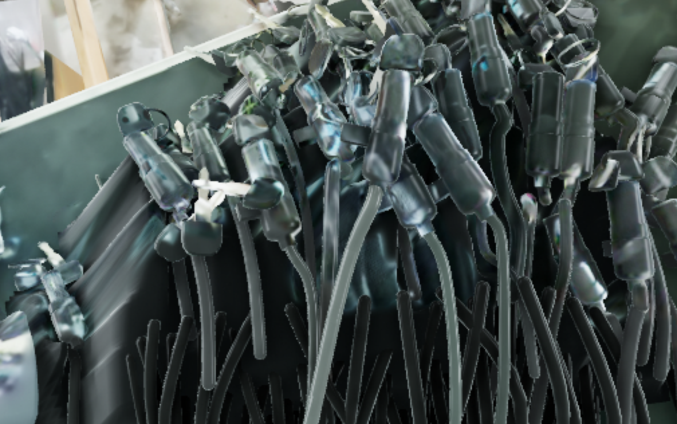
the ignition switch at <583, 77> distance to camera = 323 millimeters
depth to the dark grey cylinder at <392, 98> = 274 millimeters
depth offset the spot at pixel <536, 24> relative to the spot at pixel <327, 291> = 69 millimeters
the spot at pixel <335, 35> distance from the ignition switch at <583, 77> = 150 millimeters
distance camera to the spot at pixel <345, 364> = 324 millimeters
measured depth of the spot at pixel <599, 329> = 319 millimeters
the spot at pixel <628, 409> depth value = 312 millimeters
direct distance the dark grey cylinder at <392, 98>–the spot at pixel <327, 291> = 108 millimeters
